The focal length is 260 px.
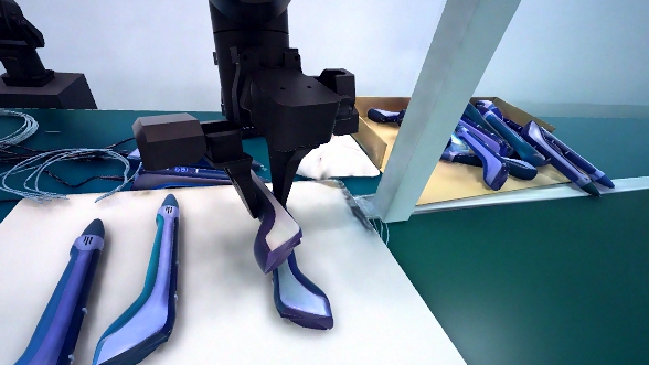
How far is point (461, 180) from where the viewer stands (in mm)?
487

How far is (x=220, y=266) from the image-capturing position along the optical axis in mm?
260

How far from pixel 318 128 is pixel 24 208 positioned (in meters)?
0.347

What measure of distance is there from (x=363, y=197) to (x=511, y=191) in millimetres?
292

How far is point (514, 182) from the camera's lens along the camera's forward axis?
51.1cm

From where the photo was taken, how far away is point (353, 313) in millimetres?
247

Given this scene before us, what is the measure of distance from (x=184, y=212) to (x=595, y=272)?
54.0cm

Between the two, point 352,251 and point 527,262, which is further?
point 527,262

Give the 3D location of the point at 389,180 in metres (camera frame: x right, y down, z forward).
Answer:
(0.084, -0.003, 0.349)

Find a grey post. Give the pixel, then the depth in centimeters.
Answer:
(471, 27), 22.4 centimeters

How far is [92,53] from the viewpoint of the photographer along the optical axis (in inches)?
56.11

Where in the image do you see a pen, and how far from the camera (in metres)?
(283, 239), 0.203 metres

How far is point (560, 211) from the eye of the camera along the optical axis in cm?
46.9

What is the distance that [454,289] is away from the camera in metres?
0.307

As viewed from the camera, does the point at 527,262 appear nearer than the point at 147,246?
No

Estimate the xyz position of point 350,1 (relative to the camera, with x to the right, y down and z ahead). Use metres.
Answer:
(0.159, -1.140, 1.658)

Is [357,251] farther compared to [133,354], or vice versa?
[357,251]

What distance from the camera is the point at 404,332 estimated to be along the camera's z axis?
0.242 meters

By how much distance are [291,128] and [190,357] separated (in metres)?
0.193
